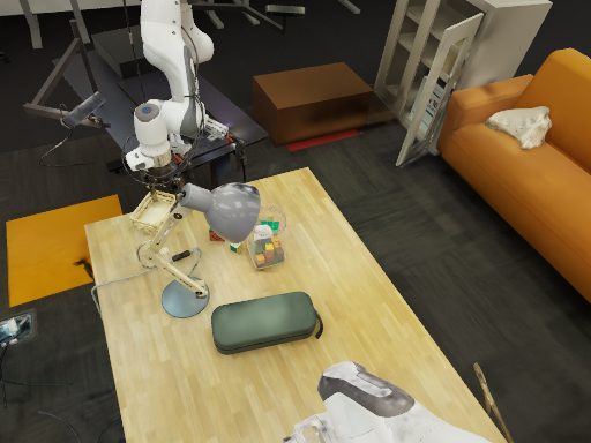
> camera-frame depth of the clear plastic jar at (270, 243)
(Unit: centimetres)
126 cm
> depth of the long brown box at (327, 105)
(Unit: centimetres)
286 cm
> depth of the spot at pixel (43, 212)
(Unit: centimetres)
234 cm
